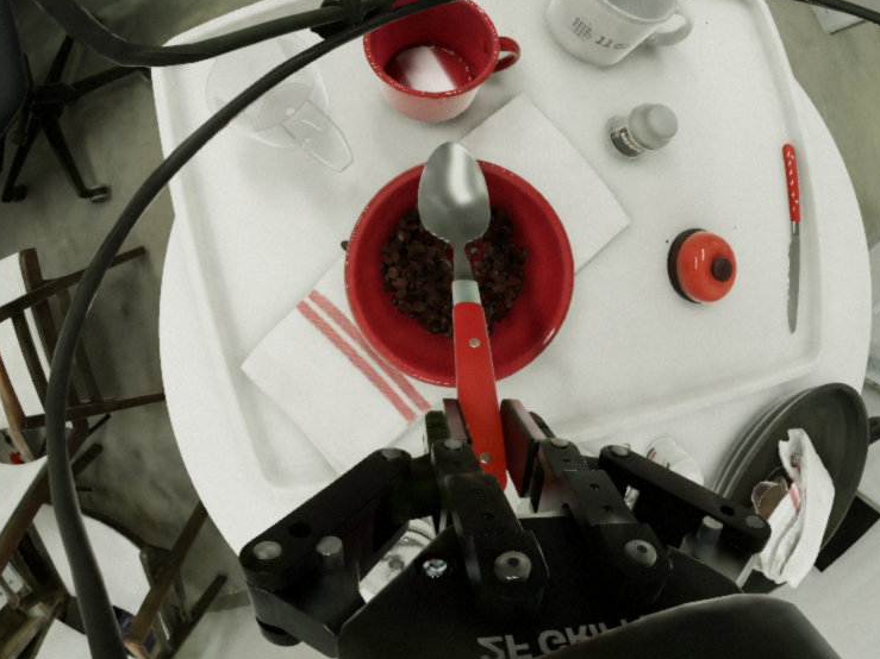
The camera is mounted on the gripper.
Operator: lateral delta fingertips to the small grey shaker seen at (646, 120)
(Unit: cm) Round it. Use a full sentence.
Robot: The left/right displacement of the small grey shaker seen at (646, 120) relative to the tool tip is 15 centimeters right.
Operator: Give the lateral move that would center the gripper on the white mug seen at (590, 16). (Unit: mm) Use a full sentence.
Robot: For the fingers to line up with the white mug seen at (590, 16), the hand should shift 111 millimeters right.
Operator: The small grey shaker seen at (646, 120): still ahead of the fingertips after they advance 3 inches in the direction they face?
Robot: yes
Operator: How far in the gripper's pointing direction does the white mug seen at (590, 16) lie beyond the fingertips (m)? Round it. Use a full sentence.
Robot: In the gripper's forward direction, the gap from the tips to the white mug seen at (590, 16) measures 0.14 meters.
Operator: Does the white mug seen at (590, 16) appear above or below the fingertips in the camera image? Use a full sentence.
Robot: The white mug seen at (590, 16) appears above the fingertips in the camera image.
